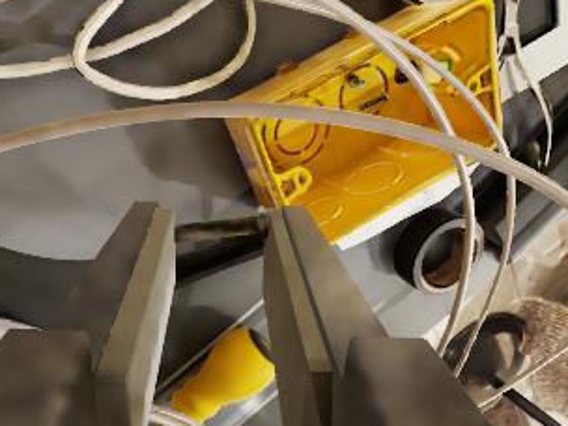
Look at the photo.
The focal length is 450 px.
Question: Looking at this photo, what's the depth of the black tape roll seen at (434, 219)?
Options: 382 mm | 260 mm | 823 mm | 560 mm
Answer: 260 mm

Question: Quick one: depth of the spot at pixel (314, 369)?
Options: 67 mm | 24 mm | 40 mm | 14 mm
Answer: 40 mm

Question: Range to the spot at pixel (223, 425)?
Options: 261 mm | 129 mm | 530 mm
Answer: 261 mm

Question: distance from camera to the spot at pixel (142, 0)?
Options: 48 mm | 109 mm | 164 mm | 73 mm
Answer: 164 mm

